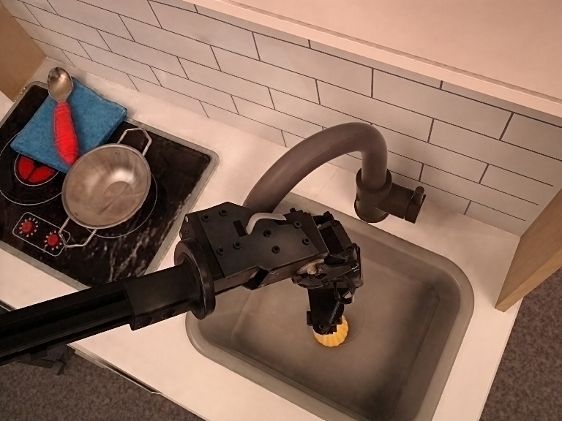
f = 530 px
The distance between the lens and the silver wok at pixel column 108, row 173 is 0.584 m.
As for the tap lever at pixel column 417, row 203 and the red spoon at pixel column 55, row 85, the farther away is the red spoon.
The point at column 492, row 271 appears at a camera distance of 0.494 m.
